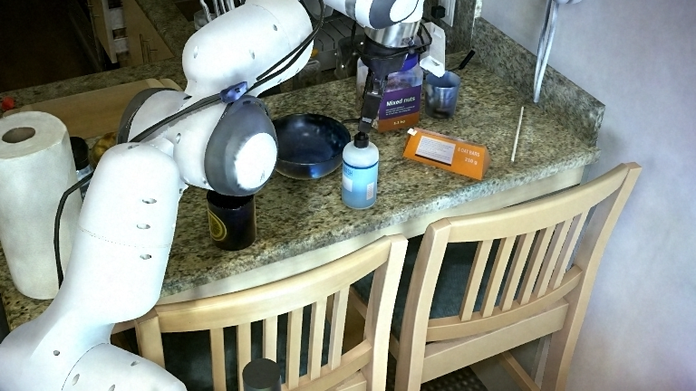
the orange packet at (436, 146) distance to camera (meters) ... 1.67
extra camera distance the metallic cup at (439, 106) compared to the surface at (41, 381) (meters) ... 0.84
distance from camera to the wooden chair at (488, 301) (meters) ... 1.63
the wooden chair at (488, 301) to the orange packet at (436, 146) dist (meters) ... 0.33
